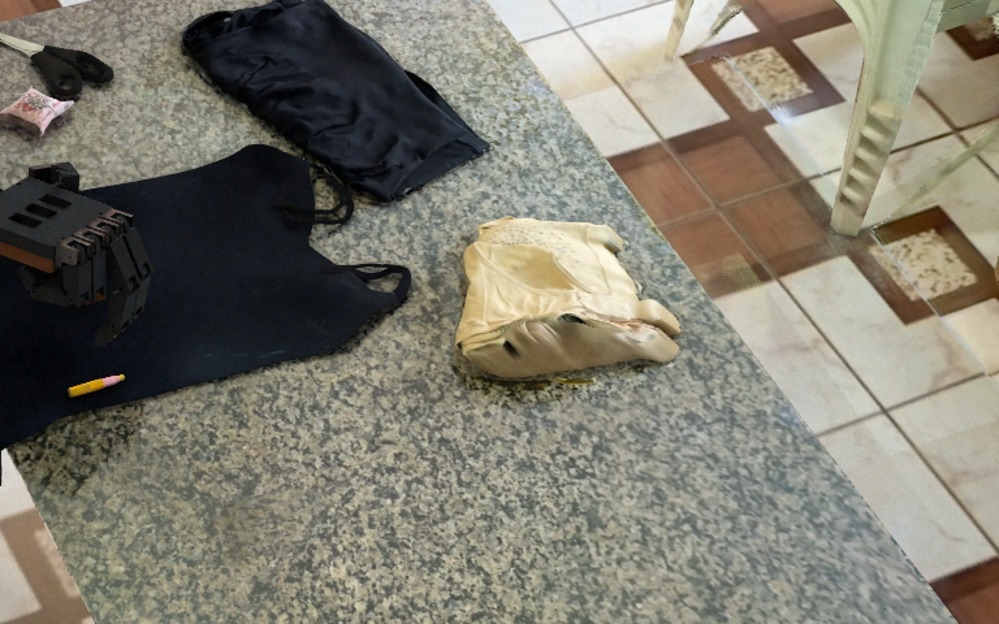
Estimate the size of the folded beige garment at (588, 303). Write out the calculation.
Physical span ≈ 24.4 cm
Opposite edges: (467, 293), (667, 310)
Span in the image = √((667 - 467)² + (310 - 293)²) = 201 px
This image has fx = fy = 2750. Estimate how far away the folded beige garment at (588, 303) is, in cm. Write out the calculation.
Distance from the camera = focal length × physical span / span in the image = 2750 × 24.4 / 201 = 333.8 cm
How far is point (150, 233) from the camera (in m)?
3.322
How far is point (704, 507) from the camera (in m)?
3.129
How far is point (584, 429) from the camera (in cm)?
319.0
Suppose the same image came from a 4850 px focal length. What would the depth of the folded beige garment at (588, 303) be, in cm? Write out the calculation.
Distance from the camera = focal length × physical span / span in the image = 4850 × 24.4 / 201 = 588.8 cm
